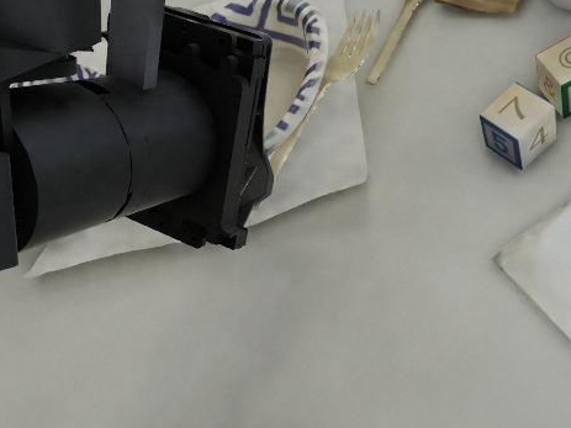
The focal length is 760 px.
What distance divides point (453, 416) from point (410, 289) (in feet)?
0.27

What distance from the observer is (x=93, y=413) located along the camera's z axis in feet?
1.56

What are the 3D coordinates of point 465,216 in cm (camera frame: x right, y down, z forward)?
(10.7, 0.2, 45.4)

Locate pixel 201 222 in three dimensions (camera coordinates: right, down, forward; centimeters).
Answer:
(-3.9, 0.5, 35.4)

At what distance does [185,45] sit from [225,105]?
3.1 cm

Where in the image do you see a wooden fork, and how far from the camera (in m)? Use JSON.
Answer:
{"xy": [337, 63], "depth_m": 0.494}

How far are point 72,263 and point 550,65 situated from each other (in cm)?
33.1

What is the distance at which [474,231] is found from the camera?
44.7 cm

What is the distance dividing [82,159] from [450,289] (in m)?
0.24

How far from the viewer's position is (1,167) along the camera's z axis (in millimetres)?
229

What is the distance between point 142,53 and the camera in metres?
0.31

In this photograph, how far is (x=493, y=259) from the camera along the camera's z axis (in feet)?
1.41

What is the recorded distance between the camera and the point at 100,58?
65.3 centimetres

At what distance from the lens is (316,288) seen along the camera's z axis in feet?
1.52

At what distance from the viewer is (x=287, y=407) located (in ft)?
1.41

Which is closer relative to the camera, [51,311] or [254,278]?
[254,278]
